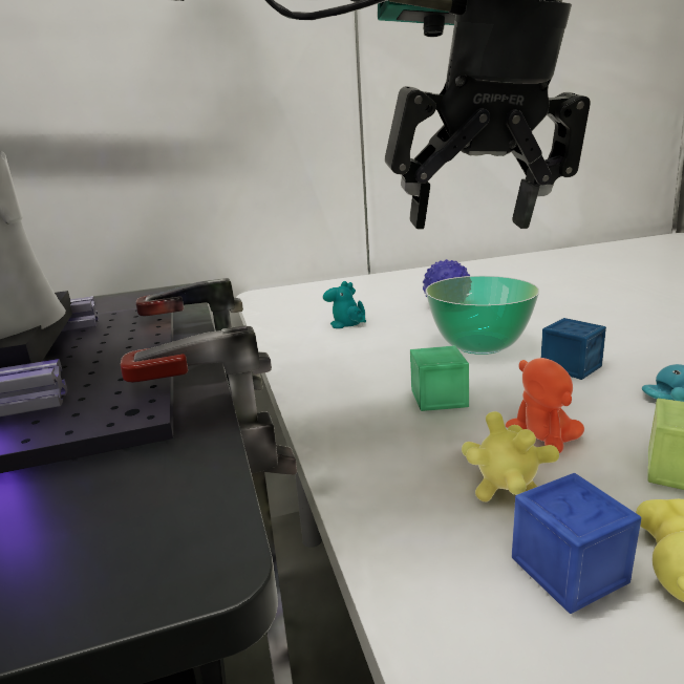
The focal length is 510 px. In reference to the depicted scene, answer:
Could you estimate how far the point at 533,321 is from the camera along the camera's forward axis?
823 mm

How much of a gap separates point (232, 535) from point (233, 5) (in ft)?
3.321

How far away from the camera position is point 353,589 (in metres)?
0.352

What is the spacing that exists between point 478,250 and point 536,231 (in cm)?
16.2

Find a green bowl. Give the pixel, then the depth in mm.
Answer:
(474, 299), 786 mm

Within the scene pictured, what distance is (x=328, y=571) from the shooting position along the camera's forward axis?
1.166 meters

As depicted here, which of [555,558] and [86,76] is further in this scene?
[86,76]

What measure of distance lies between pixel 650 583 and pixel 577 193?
1.143 m

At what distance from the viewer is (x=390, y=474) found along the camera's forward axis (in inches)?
18.50

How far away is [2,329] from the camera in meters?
0.389

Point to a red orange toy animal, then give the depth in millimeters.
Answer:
(547,373), 475 millimeters

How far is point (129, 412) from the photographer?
35.1cm

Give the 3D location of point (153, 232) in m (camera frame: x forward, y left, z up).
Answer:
(1.035, 0.384, 0.224)

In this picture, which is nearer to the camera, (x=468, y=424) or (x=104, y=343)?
(x=104, y=343)

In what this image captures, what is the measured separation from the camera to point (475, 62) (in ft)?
1.130

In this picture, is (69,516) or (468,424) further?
(468,424)

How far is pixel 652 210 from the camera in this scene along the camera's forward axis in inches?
53.57

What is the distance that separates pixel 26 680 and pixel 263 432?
23.6cm

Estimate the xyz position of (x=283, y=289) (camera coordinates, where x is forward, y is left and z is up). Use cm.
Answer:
(112.1, 12.8, 11.6)

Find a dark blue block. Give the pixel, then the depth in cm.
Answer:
(572, 348), 61.9 cm
